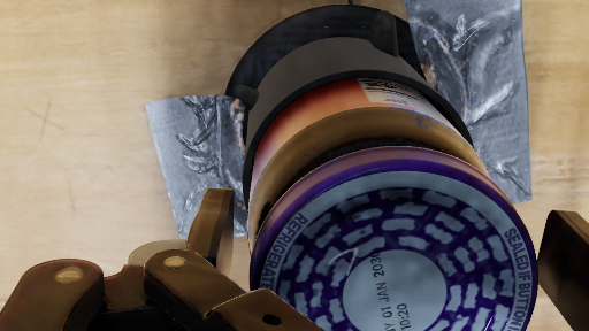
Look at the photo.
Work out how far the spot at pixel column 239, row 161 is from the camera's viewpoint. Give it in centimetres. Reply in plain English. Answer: 26 cm or so.
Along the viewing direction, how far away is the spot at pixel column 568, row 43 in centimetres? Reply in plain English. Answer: 25 cm.
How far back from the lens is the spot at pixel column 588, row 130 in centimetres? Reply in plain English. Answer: About 26 cm.
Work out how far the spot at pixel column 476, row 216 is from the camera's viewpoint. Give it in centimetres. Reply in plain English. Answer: 13 cm.
